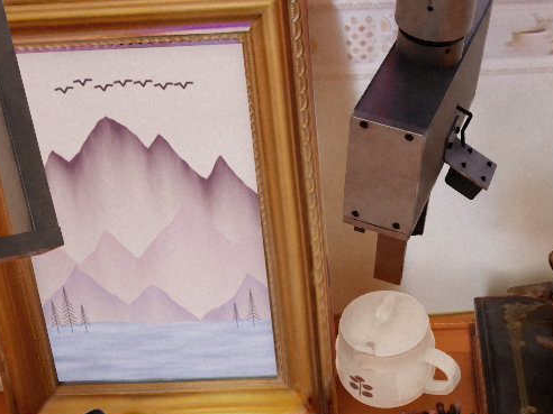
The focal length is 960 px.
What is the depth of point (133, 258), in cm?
77.9
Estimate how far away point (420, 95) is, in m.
0.556
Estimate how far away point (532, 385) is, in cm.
78.0
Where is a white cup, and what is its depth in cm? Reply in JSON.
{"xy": [380, 384], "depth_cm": 81.3}
